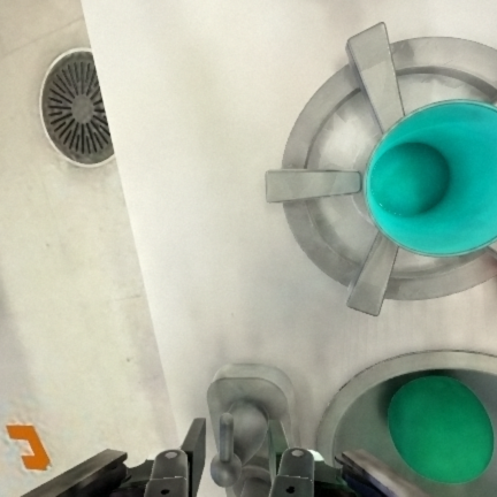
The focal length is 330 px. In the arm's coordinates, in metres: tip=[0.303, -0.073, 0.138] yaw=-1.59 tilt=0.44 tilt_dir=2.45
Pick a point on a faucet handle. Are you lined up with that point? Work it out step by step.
Faucet handle: pixel (247, 438)
Going straight down, the gripper lands at: (262, 381)
Offset right in the picture: about -0.003 m
Offset up in the picture: about -0.020 m
Picture right, in the arm's axes = (cos(yaw), sin(yaw)) = (cos(-1.59), sin(-1.59)) = (-0.019, -1.000)
Picture up, in the arm's axes = (-sin(yaw), cos(yaw)) = (1.000, -0.019)
Move = offset right * picture right + offset up * picture up = -0.003 * (-0.019, -1.000) + (-0.020) * (1.000, -0.019) = (-0.020, 0.003) m
Target = tip + move = (0.303, -0.073) + (-0.020, 0.003) = (0.283, -0.070) m
Length of the move = sqrt((-0.020)^2 + 0.003^2) = 0.02022 m
Lined up (within 0.02 m)? 0.02022 >= 0.02, so no
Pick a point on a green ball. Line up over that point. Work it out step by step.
Green ball: pixel (444, 437)
Going straight down, the gripper lands at: (262, 381)
Offset right in the picture: about 0.112 m
Offset up in the picture: about -0.031 m
Picture right, in the arm's axes = (cos(yaw), sin(yaw)) = (cos(-1.59), sin(-1.59)) = (-0.019, -1.000)
Picture up, in the arm's axes = (-sin(yaw), cos(yaw)) = (1.000, -0.019)
Move = offset right * picture right + offset up * picture up = 0.112 * (-0.019, -1.000) + (-0.031) * (1.000, -0.019) = (-0.033, -0.111) m
Target = tip + move = (0.303, -0.073) + (-0.033, -0.111) = (0.270, -0.184) m
Length of the move = sqrt((-0.033)^2 + (-0.111)^2) = 0.116 m
Lined up before moving (within 0.02 m)? 0.116 >= 0.02, so no
